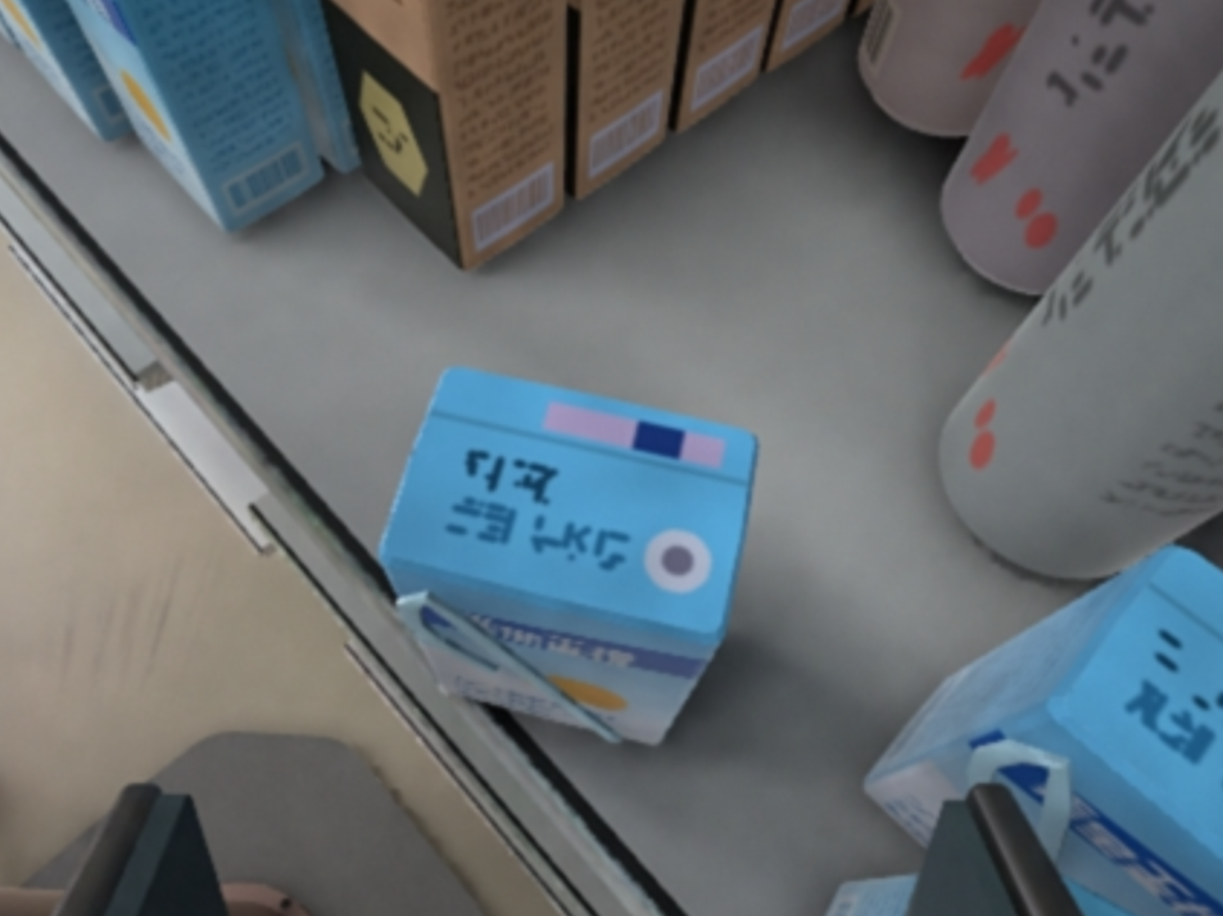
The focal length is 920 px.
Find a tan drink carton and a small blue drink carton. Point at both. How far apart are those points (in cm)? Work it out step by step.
Tan drink carton: pixel (730, 41), depth ~ 26.4 cm
Small blue drink carton: pixel (637, 544), depth ~ 13.2 cm
Gap across the image ~ 14.0 cm
Depth gap = 26.4 - 13.2 = 13.2 cm
Straight-line distance = sqrt(gap across the image**2 + depth gap**2) = sqrt(14.0**2 + 13.2**2) = 19.2 cm
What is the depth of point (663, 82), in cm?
25.7
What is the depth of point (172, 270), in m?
0.26
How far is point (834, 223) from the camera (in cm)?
26.8
